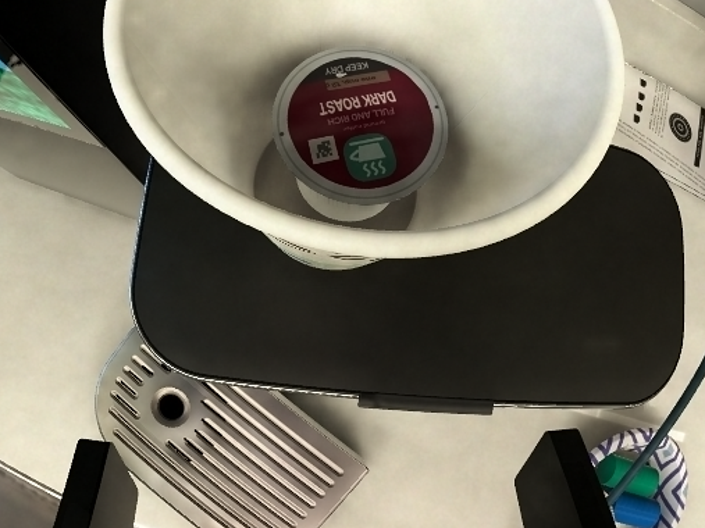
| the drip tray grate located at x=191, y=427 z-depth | 32 centimetres. |
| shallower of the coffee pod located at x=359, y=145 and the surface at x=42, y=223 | The coffee pod located at x=359, y=145. |
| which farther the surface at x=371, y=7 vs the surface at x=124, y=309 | The surface at x=124, y=309. |
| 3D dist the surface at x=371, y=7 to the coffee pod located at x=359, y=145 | 4 centimetres. |
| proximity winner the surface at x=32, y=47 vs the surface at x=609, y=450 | The surface at x=32, y=47. |
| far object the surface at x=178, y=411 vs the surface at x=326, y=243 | The surface at x=178, y=411. |
